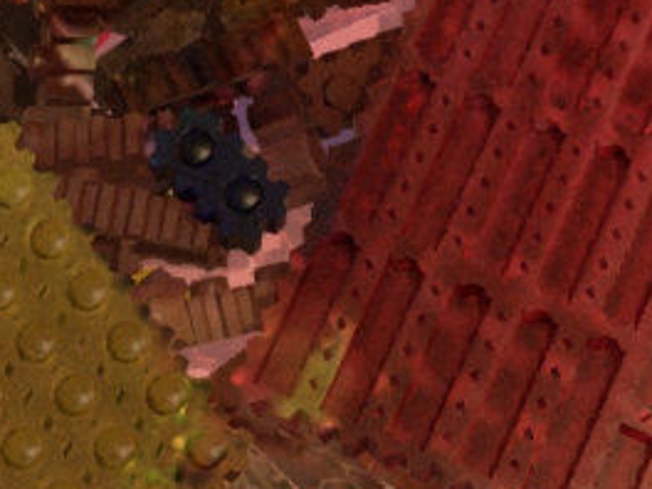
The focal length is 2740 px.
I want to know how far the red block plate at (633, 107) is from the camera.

Around 0.302 m.

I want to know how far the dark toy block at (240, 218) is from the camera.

Around 0.294 m.

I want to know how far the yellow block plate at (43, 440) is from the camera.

Around 0.284 m.

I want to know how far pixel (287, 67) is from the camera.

Around 0.307 m.

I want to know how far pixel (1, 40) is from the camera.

Around 0.321 m.

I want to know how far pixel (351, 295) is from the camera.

Around 0.293 m.

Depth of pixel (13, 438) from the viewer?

The camera is 0.284 m from pixel (13, 438).

